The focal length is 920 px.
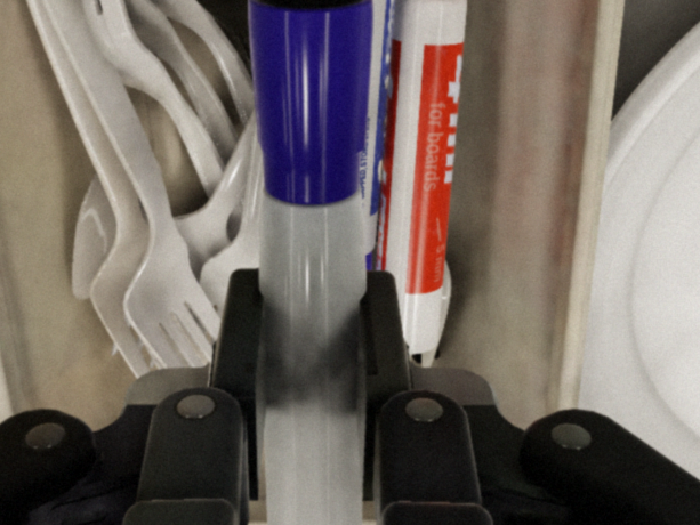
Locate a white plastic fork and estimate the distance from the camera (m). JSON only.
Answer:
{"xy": [153, 288], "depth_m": 0.255}

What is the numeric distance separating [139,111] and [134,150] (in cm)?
2.9

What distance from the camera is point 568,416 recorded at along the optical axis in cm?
12.2

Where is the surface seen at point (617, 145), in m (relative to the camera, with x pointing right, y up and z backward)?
(0.066, 0.029, -0.231)

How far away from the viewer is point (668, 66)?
0.223m

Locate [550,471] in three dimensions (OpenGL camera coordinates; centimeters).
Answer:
(2.5, -2.6, -11.4)

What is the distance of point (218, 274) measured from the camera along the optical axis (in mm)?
268

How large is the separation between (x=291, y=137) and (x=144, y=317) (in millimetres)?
131

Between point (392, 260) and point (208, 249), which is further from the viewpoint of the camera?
point (208, 249)

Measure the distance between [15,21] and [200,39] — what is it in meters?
0.047

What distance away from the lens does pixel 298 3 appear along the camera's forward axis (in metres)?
0.127

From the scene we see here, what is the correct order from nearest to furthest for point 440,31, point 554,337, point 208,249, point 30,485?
point 30,485, point 440,31, point 554,337, point 208,249

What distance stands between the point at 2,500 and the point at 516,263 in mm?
168

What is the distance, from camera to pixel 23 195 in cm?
23.4

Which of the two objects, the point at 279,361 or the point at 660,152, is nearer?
the point at 279,361

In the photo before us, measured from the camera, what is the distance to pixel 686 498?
0.358 feet

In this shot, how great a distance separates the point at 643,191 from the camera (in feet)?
0.825

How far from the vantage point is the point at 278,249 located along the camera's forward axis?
5.73 inches
